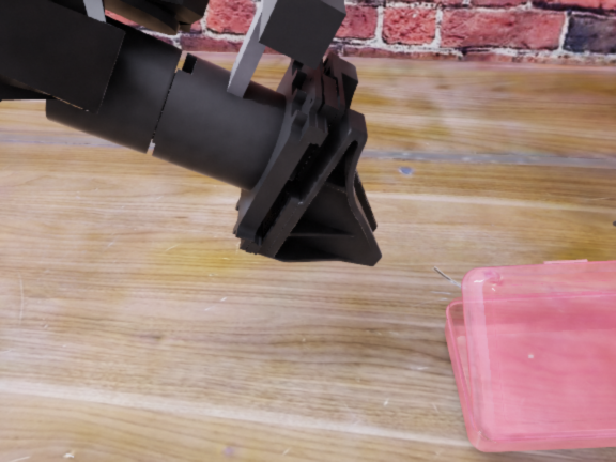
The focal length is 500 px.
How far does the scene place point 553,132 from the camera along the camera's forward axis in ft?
2.154

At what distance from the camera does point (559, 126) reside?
0.664m

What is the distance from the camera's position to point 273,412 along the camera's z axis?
16.23 inches

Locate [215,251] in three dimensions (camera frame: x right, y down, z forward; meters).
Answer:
(-0.099, 0.022, 0.542)

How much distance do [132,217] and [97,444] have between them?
0.861 ft

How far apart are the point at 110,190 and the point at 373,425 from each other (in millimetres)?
423

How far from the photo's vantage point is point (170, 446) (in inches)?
15.71

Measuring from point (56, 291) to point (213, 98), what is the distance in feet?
1.201

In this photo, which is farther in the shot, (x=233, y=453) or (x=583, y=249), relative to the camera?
(x=583, y=249)

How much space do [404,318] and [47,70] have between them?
0.366 meters

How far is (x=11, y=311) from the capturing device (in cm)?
50.3

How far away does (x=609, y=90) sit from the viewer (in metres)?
0.720

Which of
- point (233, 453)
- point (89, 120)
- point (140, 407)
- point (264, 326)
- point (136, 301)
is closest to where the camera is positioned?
point (89, 120)

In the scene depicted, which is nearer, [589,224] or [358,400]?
[358,400]

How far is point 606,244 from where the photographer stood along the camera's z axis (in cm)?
51.4

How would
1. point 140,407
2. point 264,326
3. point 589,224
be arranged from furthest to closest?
point 589,224 > point 264,326 > point 140,407

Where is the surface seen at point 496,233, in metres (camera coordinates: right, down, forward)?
(0.206, 0.003, 0.534)

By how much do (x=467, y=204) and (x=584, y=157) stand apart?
18.3 centimetres

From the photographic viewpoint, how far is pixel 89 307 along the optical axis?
1.643 feet

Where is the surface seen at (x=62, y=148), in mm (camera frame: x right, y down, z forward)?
(-331, -112, 693)

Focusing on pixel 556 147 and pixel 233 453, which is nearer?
pixel 233 453

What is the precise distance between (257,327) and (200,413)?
3.56 inches

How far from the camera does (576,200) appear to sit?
0.563m
